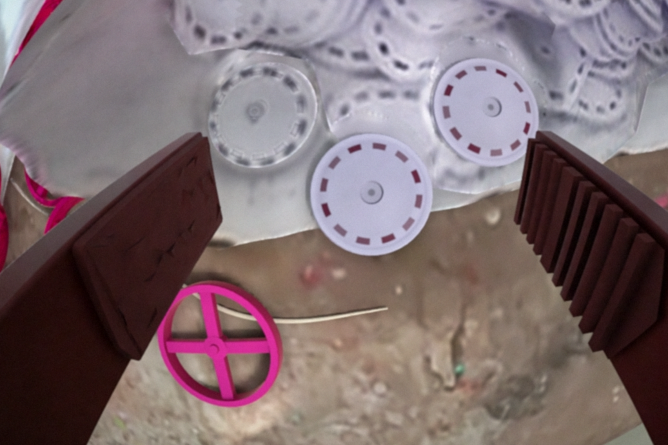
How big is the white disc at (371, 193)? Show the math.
Physical span ≈ 5.3 cm
Opposite edges: (371, 133), (371, 255)
Span in the image = 255 − 133 = 122 px
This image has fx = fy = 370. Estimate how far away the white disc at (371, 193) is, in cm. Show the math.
Depth = focal length × physical span / span in the image = 370 × 5.3 / 122 = 16.1 cm
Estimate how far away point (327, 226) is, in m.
0.154
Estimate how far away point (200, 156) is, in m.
0.069
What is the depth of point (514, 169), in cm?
15.8
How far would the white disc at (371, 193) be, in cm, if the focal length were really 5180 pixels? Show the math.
Depth = focal length × physical span / span in the image = 5180 × 5.3 / 122 = 225.0 cm
